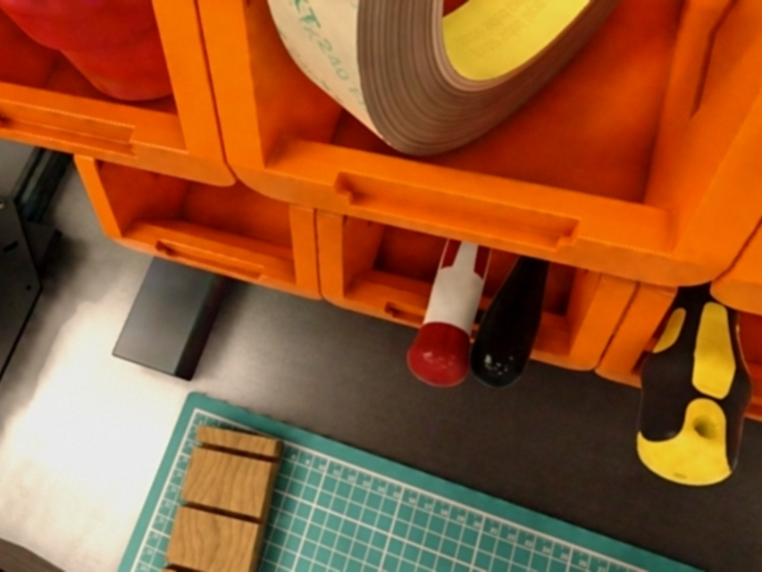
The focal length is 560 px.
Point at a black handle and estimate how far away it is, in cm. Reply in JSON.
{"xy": [515, 295], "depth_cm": 19.2}
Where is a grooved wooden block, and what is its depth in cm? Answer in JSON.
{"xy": [212, 515], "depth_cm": 34.1}
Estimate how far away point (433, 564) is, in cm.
32.7
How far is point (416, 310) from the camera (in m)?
0.218
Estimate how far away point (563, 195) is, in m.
0.113
